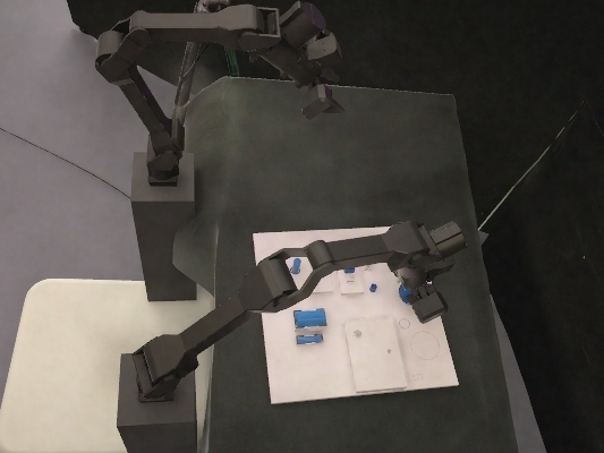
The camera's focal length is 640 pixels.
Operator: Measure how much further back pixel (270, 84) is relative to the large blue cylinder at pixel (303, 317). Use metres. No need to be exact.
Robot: approx. 0.4 m
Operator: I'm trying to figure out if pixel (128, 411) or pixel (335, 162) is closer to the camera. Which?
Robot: pixel (128, 411)
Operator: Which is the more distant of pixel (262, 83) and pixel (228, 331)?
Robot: pixel (262, 83)
